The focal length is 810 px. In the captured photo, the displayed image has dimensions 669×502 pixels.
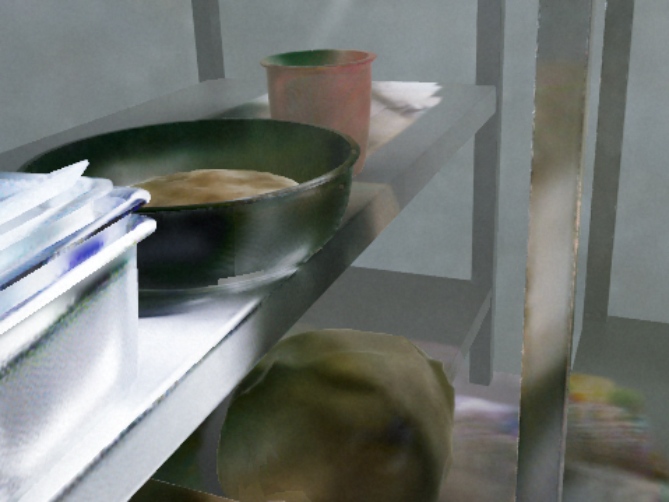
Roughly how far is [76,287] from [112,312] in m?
0.040

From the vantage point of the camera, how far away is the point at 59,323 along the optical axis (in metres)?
0.380

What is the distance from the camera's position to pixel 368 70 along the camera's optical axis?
815mm

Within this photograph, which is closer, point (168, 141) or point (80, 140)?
point (80, 140)

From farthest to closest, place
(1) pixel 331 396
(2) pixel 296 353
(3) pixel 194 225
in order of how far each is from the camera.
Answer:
(2) pixel 296 353 → (1) pixel 331 396 → (3) pixel 194 225

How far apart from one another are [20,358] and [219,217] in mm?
218

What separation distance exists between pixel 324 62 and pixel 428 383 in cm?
36.9

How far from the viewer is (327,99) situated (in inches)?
31.22

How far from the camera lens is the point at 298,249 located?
60.5 centimetres

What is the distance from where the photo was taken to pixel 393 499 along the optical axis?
77.1 centimetres

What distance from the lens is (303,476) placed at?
781 millimetres

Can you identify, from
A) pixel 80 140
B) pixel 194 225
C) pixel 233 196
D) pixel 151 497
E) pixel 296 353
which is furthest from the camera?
pixel 296 353

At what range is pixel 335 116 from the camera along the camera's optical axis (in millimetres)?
802

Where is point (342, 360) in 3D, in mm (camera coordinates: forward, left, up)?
(898, -9, -120)

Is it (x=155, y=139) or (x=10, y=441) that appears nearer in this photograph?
(x=10, y=441)

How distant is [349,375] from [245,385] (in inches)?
4.86

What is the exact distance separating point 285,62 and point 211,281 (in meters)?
0.367

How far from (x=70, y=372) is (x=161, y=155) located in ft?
1.404

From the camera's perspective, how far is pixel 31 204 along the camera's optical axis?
410 millimetres

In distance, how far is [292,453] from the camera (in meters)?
0.790

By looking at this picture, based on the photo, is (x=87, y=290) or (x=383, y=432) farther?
(x=383, y=432)

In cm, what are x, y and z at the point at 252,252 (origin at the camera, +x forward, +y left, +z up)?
(57.6, 5.9, -0.1)

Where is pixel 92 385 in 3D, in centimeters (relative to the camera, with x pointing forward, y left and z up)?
(41.8, 12.6, -7.0)
